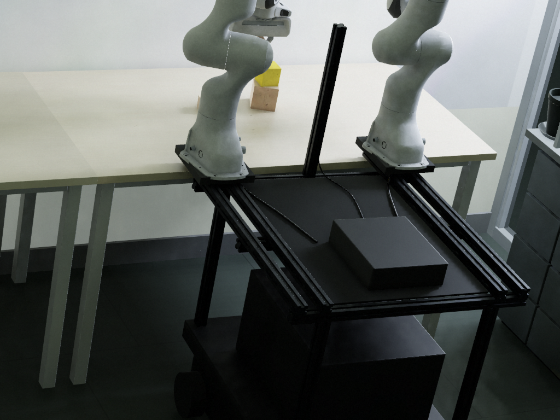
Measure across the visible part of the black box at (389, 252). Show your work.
Physical size ≈ 26.4 cm
Edges: (339, 255), (436, 250)
Size in the image = √((436 - 339)² + (255 - 250)²) = 97 px
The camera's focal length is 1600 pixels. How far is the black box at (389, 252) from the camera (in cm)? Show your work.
Distance = focal length × physical size / size in the image = 1600 × 26.4 / 97 = 435.5 cm
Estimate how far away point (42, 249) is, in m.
5.437
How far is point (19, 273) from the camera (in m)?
5.367
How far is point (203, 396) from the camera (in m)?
4.818
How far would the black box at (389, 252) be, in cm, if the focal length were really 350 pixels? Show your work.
Distance = focal length × physical size / size in the image = 350 × 26.4 / 97 = 95.3 cm
